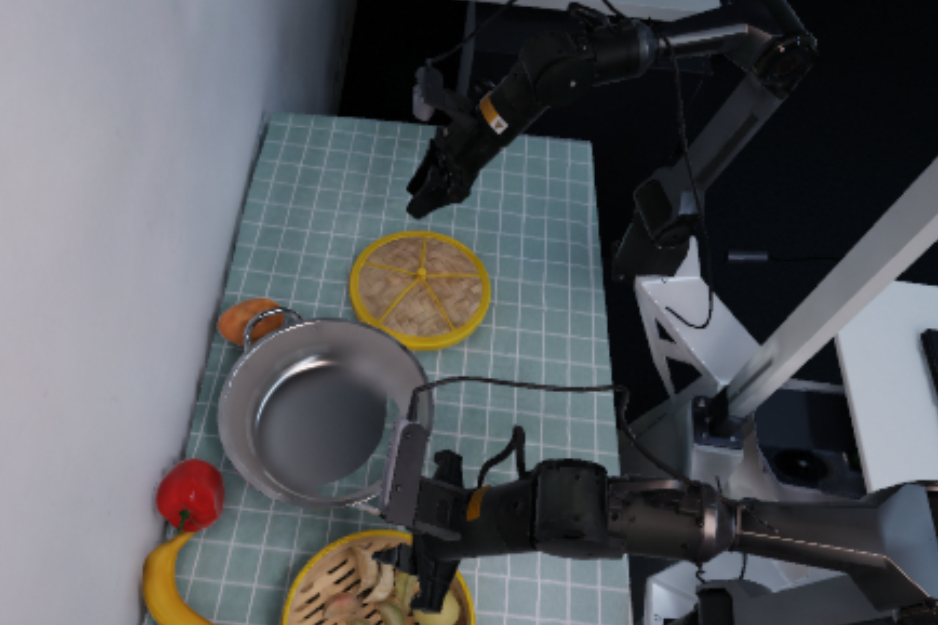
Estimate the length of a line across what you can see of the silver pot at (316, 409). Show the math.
Actual size ≈ 22.4 cm
Edge pixels: (227, 376), (382, 435)
Size in the image = √((382 − 227)² + (435 − 376)²) = 166 px
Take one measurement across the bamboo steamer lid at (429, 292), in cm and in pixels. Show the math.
Actual size ≈ 22.1 cm
Edge pixels: (361, 254), (481, 322)
Size in the image = √((481 − 361)² + (322 − 254)²) = 138 px
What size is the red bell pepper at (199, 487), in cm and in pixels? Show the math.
Actual size ≈ 8.4 cm
Edge pixels: (168, 519), (218, 470)
Size in the image = √((218 − 168)² + (519 − 470)²) = 70 px
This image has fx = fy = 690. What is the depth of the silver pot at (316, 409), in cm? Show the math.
Distance from the camera = focal length × actual size ÷ size in the image = 690 × 22.4 ÷ 166 = 93.1 cm
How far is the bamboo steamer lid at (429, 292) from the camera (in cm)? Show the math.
Distance from the camera = focal length × actual size ÷ size in the image = 690 × 22.1 ÷ 138 = 110.5 cm
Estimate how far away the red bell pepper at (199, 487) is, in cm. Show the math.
Distance from the camera = focal length × actual size ÷ size in the image = 690 × 8.4 ÷ 70 = 82.8 cm
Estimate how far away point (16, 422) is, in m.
0.53
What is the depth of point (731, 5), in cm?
74.1
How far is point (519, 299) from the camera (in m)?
1.09
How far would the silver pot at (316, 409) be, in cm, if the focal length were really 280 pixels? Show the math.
Distance from the camera = focal length × actual size ÷ size in the image = 280 × 22.4 ÷ 166 = 37.8 cm
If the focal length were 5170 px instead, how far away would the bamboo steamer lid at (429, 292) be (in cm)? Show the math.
Distance from the camera = focal length × actual size ÷ size in the image = 5170 × 22.1 ÷ 138 = 827.9 cm
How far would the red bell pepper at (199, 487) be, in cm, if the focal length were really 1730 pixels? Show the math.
Distance from the camera = focal length × actual size ÷ size in the image = 1730 × 8.4 ÷ 70 = 207.6 cm
